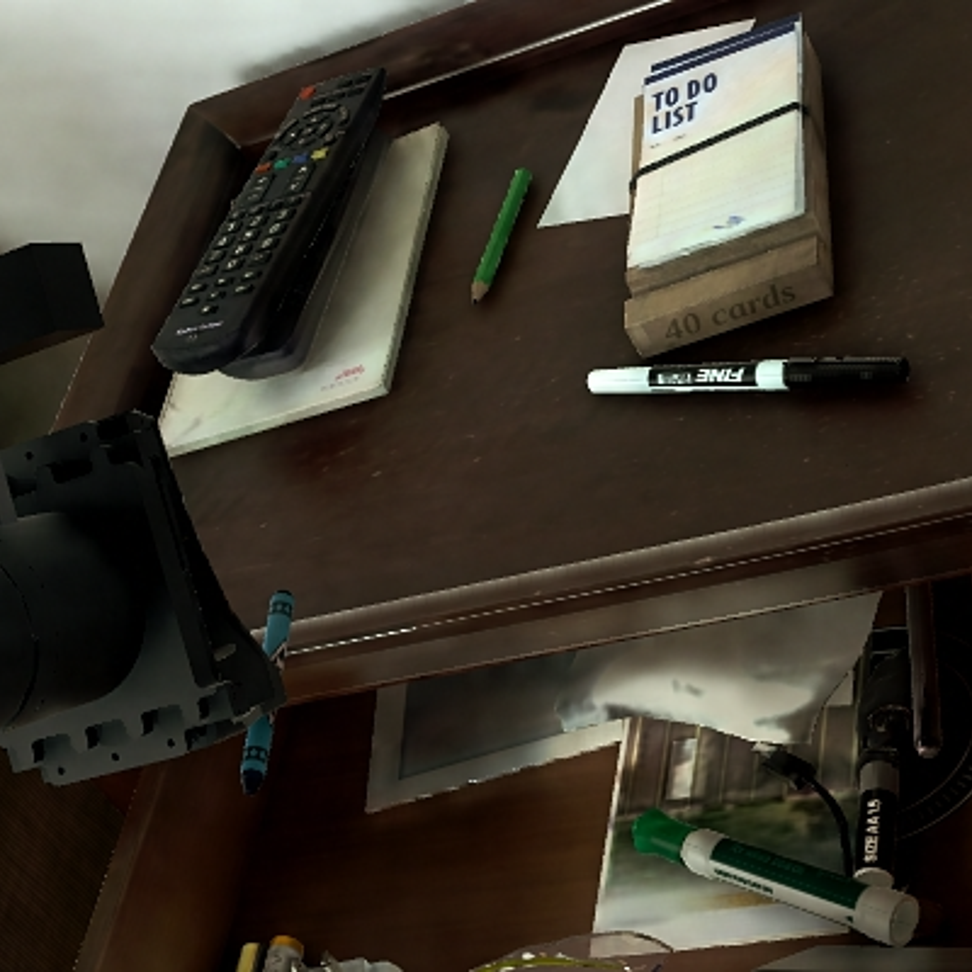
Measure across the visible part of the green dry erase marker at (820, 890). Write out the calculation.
Actual size ≈ 9.1 cm
Edge pixels: (685, 840), (915, 926)
Size in the image = sqrt((915 - 685)^2 + (926 - 840)^2) = 246 px
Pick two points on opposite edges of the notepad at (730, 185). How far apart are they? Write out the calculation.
Actual size ≈ 8.6 cm
Edge pixels: (629, 192), (828, 180)
Size in the image = sqrt((828 - 629)^2 + (192 - 180)^2) = 199 px
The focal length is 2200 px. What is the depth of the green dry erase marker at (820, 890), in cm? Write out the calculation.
Distance from the camera = focal length * actual size / size in the image = 2200 * 9.1 / 246 = 81.4 cm
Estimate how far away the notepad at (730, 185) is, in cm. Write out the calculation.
Distance from the camera = focal length * actual size / size in the image = 2200 * 8.6 / 199 = 95.1 cm
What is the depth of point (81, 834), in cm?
139.5
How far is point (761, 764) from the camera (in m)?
0.830
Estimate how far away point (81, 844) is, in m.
1.393
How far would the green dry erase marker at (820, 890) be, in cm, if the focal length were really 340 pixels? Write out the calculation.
Distance from the camera = focal length * actual size / size in the image = 340 * 9.1 / 246 = 12.6 cm
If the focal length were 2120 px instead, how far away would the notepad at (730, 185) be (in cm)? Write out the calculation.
Distance from the camera = focal length * actual size / size in the image = 2120 * 8.6 / 199 = 91.6 cm
